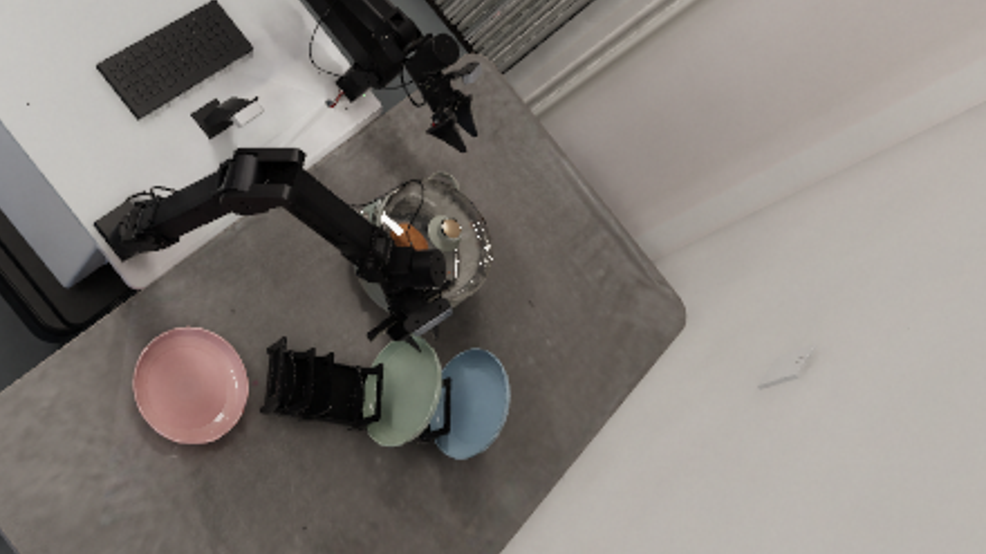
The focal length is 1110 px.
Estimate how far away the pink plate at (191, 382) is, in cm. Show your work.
True size: about 20.0 cm
Edges: (148, 343), (233, 428)
Apparent size = sqrt((233 - 148)^2 + (428 - 343)^2) = 120 px
Depth = focal length * true size / apparent size = 1110 * 20.0 / 120 = 185.0 cm
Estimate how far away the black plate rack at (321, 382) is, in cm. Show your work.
True size: about 11.9 cm
Edges: (316, 421), (329, 352)
Apparent size = sqrt((329 - 316)^2 + (421 - 352)^2) = 70 px
Depth = focal length * true size / apparent size = 1110 * 11.9 / 70 = 188.7 cm
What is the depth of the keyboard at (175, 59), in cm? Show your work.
True size: about 12.9 cm
Edges: (157, 29), (193, 87)
Apparent size = sqrt((193 - 157)^2 + (87 - 29)^2) = 68 px
Depth = focal length * true size / apparent size = 1110 * 12.9 / 68 = 210.6 cm
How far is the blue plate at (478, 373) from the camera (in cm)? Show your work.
True size: about 19.1 cm
Edges: (469, 457), (479, 349)
Apparent size = sqrt((479 - 469)^2 + (457 - 349)^2) = 108 px
Depth = focal length * true size / apparent size = 1110 * 19.1 / 108 = 196.3 cm
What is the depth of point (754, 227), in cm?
278.9
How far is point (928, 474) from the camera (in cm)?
129.0
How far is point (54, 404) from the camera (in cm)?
174.9
